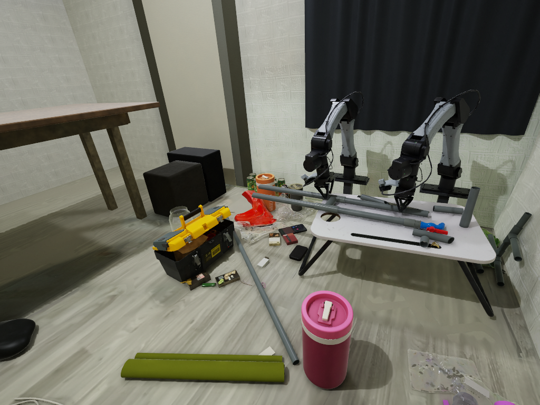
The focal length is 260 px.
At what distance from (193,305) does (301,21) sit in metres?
1.511

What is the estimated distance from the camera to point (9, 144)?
0.979 meters

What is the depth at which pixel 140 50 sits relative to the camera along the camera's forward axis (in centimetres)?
204.2

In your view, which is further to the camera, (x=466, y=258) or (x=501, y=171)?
(x=501, y=171)

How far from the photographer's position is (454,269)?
111.7cm

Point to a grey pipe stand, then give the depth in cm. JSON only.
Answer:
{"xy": [516, 251], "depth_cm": 96.8}

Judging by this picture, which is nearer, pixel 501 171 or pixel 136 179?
pixel 501 171

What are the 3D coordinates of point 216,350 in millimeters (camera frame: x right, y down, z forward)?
(-177, 490, 858)

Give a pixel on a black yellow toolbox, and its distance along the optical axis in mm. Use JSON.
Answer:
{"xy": [212, 253], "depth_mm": 1227}

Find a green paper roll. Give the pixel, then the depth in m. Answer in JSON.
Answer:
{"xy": [270, 367], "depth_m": 0.763}

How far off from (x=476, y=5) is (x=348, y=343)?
53.96 inches

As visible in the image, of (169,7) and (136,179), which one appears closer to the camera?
(169,7)

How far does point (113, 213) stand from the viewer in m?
1.823

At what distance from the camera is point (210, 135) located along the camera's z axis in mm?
2048

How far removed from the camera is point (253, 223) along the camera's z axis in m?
1.498

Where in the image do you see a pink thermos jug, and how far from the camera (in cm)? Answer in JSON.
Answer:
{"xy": [323, 369], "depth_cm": 68.7}

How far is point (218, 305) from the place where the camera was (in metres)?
1.026

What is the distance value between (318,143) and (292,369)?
32.83 inches

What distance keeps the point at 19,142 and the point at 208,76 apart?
3.894 ft

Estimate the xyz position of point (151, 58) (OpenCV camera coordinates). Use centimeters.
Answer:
(-92.0, -112.1, 201.2)

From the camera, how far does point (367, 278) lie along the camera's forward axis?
1.104 meters
